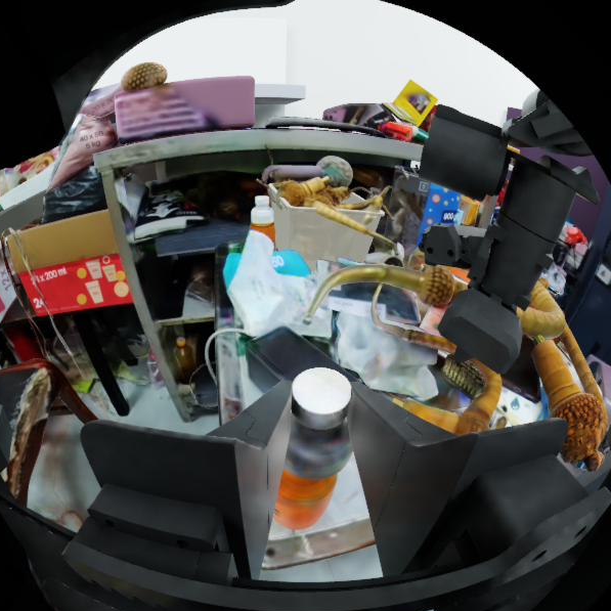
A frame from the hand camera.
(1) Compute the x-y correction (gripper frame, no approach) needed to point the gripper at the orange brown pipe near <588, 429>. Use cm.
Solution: It's 29.4 centimeters to the right and 8.6 centimeters down.
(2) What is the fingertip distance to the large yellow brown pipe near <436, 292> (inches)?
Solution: I'd put it at 10.4 inches.
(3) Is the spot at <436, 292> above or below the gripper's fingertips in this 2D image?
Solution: In the 2D image, the spot at <436, 292> is above the gripper's fingertips.
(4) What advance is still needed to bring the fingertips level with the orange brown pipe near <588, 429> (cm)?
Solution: About 3.4 centimeters, forward only.
